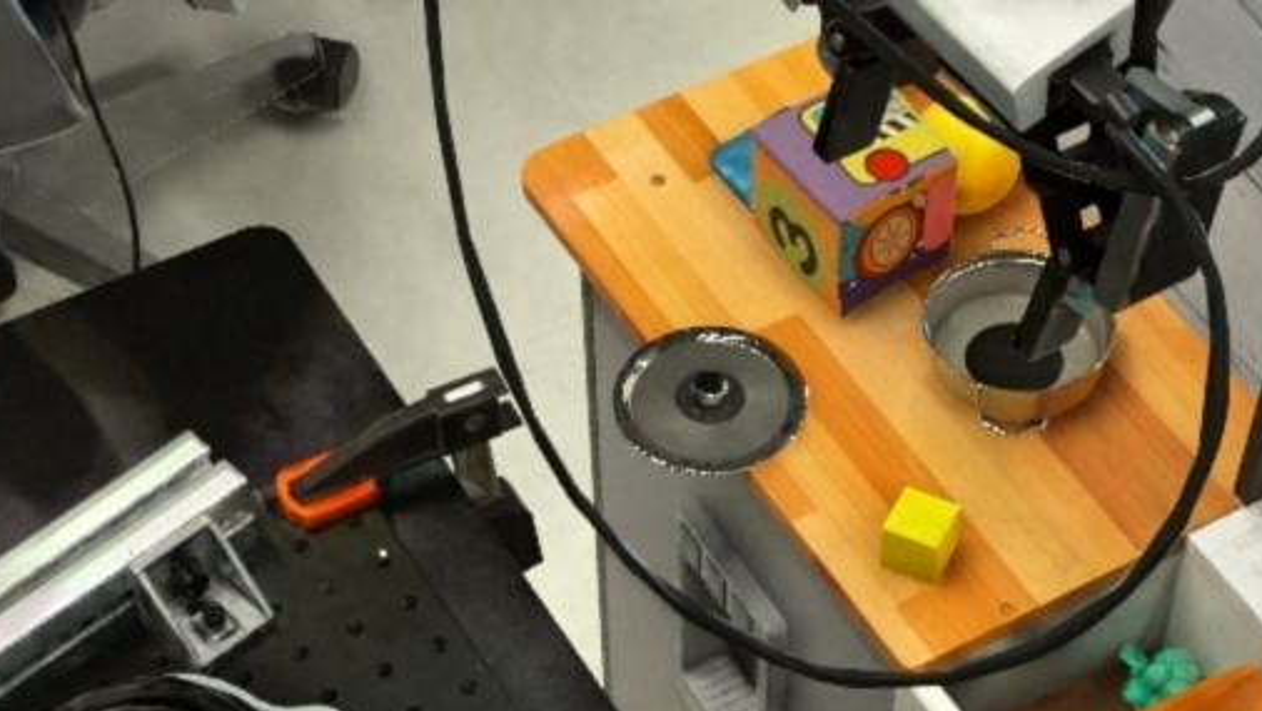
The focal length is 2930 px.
**how wide the pot lid is?**
0.1 m

**How far does the camera sit from the toy cube located at [856, 203]?
a) 1.5 m
b) 2.2 m**
a

**How far off is the yellow block from whoever took this picture?
a) 0.2 m
b) 1.4 m
c) 0.8 m
d) 0.4 m**
b

